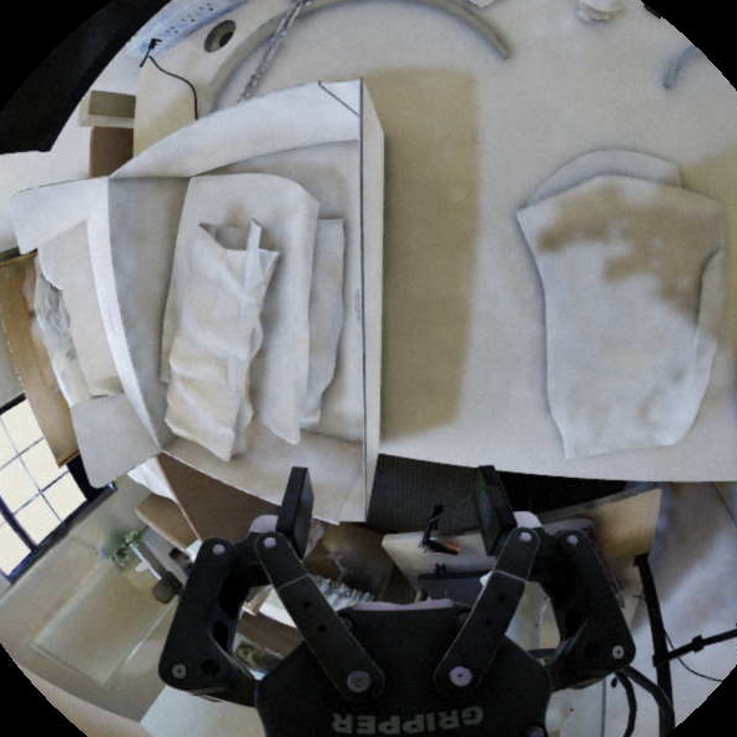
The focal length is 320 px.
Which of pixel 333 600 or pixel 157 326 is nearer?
pixel 157 326

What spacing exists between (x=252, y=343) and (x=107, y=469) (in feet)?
1.110

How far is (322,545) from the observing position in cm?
167.5

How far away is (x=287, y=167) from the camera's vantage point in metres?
0.313

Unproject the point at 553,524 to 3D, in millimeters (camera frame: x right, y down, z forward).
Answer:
(387, 326, 531)

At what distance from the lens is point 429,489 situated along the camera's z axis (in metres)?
1.646

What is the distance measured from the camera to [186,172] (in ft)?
1.074

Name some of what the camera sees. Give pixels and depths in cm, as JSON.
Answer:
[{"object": "white folded cloth", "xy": [617, 225], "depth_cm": 21.1}]

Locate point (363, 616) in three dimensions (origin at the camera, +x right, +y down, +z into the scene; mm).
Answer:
(-2, 72, 73)

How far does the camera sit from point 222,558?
3.41 inches

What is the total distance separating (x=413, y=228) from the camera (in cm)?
30.6

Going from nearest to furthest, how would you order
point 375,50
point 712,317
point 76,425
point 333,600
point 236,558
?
point 236,558 → point 712,317 → point 375,50 → point 76,425 → point 333,600

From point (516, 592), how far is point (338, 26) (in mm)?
502

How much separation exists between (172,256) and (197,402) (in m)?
0.213

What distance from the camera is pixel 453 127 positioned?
0.811ft

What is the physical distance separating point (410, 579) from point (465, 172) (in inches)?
37.18

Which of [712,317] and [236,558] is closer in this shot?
[236,558]

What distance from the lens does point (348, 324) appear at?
0.367m
